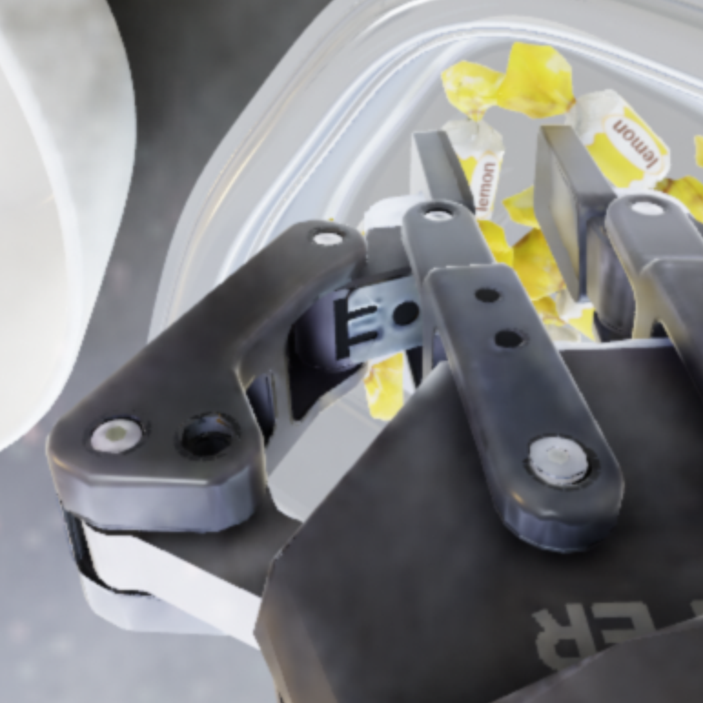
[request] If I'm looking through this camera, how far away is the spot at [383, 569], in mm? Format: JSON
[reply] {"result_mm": 76}
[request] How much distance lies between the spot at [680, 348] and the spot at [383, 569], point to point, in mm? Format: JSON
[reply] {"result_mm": 47}
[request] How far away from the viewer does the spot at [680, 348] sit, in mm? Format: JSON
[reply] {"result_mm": 96}
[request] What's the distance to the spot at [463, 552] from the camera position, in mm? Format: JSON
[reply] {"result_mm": 76}
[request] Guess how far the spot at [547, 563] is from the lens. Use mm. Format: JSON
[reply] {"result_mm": 75}
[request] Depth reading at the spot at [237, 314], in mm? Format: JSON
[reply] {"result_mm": 103}
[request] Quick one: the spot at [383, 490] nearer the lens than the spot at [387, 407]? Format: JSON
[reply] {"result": true}
